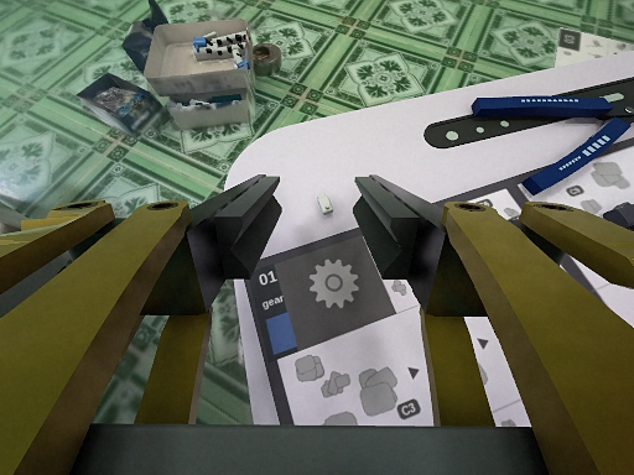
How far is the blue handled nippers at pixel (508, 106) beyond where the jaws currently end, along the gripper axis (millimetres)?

68

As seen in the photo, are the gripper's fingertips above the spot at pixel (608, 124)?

no

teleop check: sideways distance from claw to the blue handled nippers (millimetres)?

141 to the right

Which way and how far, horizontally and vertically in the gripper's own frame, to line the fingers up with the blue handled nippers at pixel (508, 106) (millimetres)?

141 to the right / 49 up

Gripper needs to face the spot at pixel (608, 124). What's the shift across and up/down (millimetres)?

207 to the right / 37 up

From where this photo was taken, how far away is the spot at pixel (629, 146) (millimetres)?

165

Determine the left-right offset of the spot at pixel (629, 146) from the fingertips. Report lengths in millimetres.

225 to the right

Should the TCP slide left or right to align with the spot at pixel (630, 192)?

right

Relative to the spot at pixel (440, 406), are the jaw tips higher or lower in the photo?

higher

